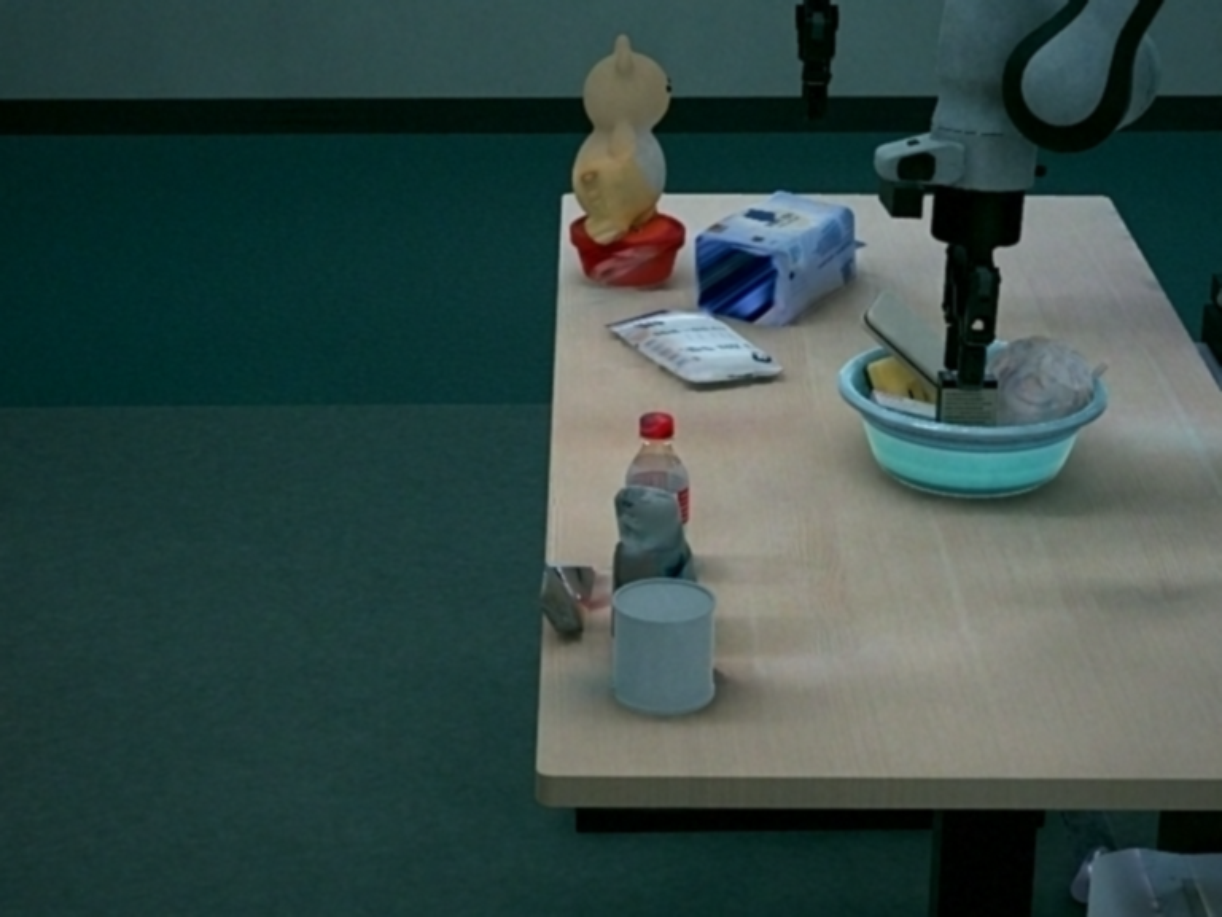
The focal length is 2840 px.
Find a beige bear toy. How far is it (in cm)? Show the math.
Pixel: (630, 163)
Opposite edges: (614, 241), (628, 38)
Size in the image = sqrt((628 - 614)^2 + (241 - 38)^2) = 203 px
Physical size ≈ 21.1 cm
Depth = focal length * physical size / size in the image = 2840 * 21.1 / 203 = 295.2 cm
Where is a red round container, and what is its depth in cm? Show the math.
Pixel: (626, 268)
Opposite edges: (577, 252), (682, 247)
Size in the image = sqrt((682 - 577)^2 + (252 - 247)^2) = 105 px
Physical size ≈ 10.9 cm
Depth = focal length * physical size / size in the image = 2840 * 10.9 / 105 = 294.8 cm
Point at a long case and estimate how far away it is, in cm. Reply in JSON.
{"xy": [899, 339], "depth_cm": 247.9}
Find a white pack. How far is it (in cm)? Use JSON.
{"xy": [700, 360], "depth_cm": 266.0}
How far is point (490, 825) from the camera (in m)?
3.390
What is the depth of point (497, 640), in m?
3.864
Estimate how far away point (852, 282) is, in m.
2.951
